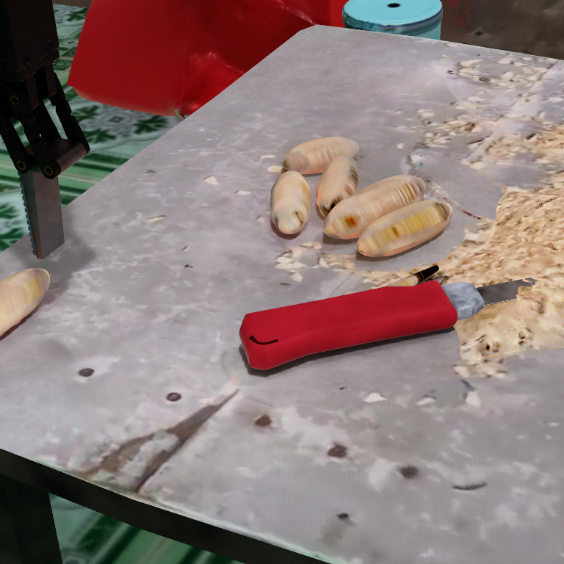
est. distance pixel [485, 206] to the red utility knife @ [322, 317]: 0.211m
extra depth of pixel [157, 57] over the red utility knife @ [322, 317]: 0.906m
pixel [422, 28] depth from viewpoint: 1.540m
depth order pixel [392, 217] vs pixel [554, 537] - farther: Pixel [392, 217]
